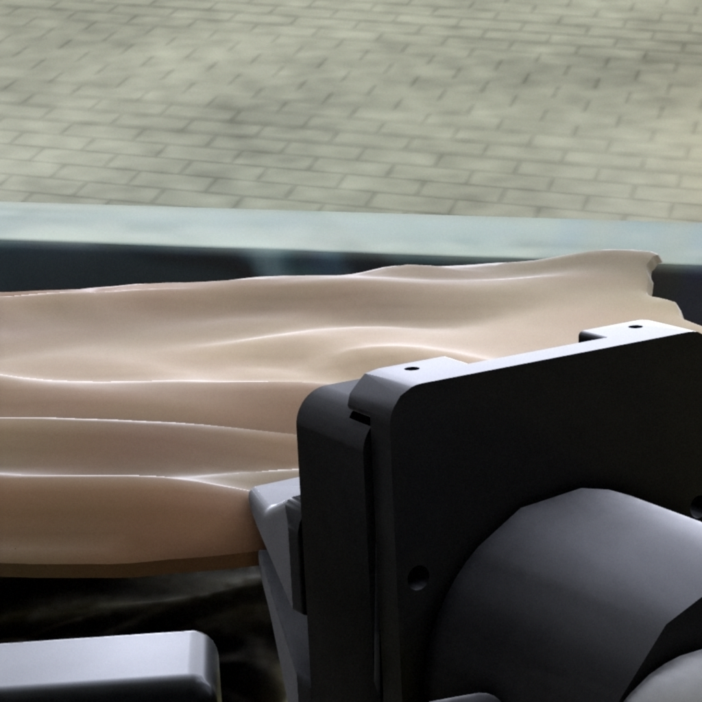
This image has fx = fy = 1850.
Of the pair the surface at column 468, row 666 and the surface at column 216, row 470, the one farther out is the surface at column 216, row 470.
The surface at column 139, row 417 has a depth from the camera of 49 cm.
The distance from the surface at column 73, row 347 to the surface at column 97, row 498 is 18 cm.
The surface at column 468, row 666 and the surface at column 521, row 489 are 3 cm apart.
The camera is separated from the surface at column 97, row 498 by 39 cm.
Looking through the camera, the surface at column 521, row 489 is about 30 cm away.
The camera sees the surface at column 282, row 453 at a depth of 44 cm.
